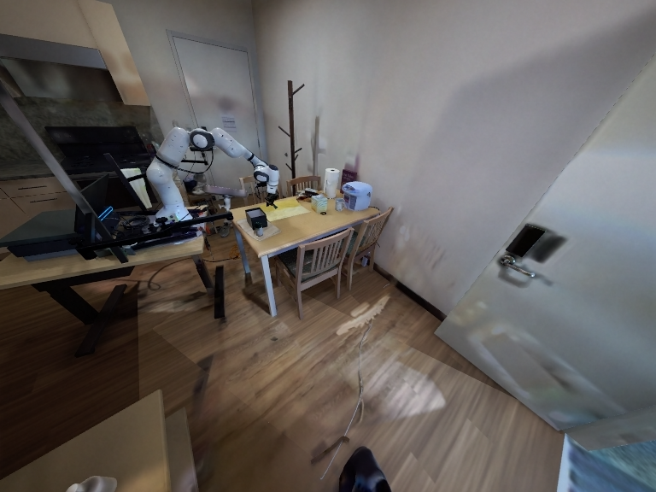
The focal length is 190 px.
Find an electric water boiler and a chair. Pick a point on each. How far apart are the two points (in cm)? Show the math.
Electric water boiler: at (354, 199), depth ≈ 184.1 cm
Chair: at (379, 221), depth ≈ 170.2 cm
Gap in the image plane ≈ 30.9 cm
Depth gap = 184.1 − 170.2 = 13.9 cm
Distance = √(gap in the image plane² + depth gap²) = √(30.9² + 13.9²) = 33.9 cm
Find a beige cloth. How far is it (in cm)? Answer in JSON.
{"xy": [270, 231], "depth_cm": 150.3}
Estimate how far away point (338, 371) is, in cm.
144.2
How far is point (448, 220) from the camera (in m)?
1.521
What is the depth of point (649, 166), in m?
0.718
